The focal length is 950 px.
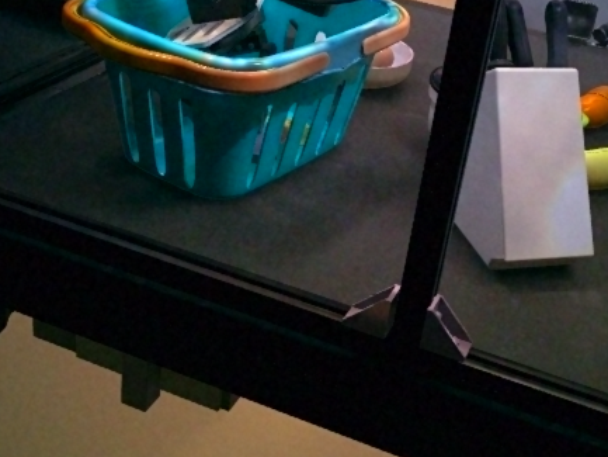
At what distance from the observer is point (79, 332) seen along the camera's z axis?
72.2cm

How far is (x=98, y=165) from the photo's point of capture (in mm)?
770

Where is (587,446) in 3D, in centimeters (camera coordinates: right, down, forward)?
(16.5, 12.7, 55.0)

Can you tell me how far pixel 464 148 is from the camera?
1.667ft

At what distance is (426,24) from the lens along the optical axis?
118.8 centimetres

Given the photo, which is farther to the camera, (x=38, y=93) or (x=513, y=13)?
(x=38, y=93)

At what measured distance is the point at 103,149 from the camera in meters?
0.79

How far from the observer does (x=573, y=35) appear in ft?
3.88

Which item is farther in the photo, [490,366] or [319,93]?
[319,93]

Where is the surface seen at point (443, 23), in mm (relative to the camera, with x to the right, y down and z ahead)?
(177, -261, 1202)

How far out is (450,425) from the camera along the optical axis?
584mm

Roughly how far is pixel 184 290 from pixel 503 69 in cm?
27.3

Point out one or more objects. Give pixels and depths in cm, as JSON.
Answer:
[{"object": "turquoise basket", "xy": [280, 78], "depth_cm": 65.2}, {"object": "toy knife", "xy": [556, 47], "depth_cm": 69.5}]

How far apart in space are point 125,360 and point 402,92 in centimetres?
81.5

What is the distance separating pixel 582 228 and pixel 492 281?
0.08 meters

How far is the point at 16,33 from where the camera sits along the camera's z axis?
1.00 meters

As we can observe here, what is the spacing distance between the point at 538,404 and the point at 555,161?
19.8 centimetres
